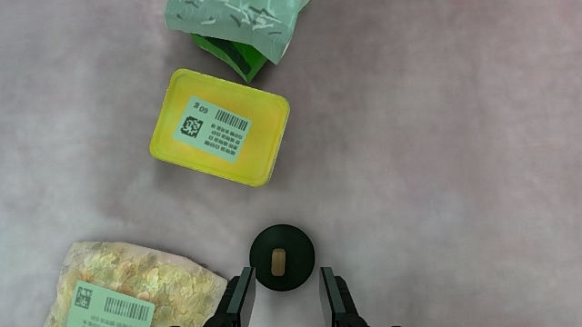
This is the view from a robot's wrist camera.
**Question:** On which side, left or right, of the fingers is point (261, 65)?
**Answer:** Should be left.

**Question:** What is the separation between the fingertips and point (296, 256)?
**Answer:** It measures 5.7 centimeters.

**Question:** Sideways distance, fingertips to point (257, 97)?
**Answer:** For point (257, 97): 2.2 centimeters left.

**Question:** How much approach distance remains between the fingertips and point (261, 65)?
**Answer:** Still 10.0 centimeters.

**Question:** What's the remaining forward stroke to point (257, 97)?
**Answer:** About 4.2 centimeters.

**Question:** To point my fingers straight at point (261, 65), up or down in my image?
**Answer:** It has to go up to point at point (261, 65).

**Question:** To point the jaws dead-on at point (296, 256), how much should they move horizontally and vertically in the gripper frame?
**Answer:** To line the gripper up with point (296, 256) in its own frame, it should move 0.8 centimeters right and 1.4 centimeters down.

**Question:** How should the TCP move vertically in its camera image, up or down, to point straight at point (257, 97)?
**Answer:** Direction: up.

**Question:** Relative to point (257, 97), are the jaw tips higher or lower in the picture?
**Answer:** The jaw tips are lower in the picture.

